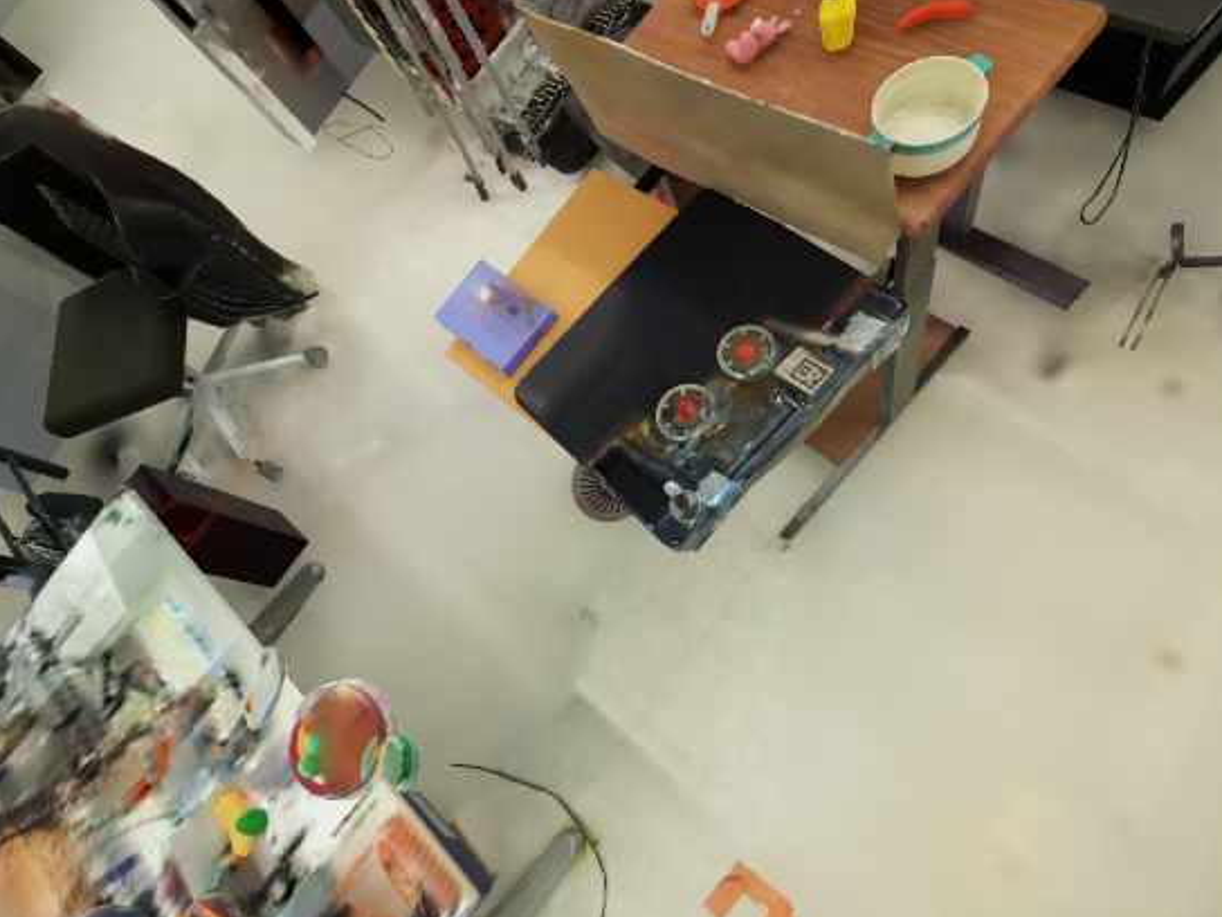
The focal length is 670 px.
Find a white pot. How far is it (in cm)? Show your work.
Location: (937, 106)
Opposite edges: (871, 103), (979, 121)
Span in the image = sqrt((979 - 871)**2 + (121 - 103)**2) = 109 px
True span ~ 13.0 cm
Distance = focal length * true span / span in the image = 670 * 13.0 / 109 = 79.9 cm
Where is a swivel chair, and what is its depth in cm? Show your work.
Location: (124, 356)
Opposite edges: (43, 426), (188, 175)
Span in the image = sqrt((188 - 43)**2 + (426 - 175)**2) = 290 px
True span ~ 79.3 cm
Distance = focal length * true span / span in the image = 670 * 79.3 / 290 = 183.2 cm
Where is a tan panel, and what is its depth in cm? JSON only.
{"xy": [825, 169], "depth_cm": 80.3}
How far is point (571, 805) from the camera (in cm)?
155.7
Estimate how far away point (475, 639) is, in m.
1.75
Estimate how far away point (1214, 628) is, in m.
1.23
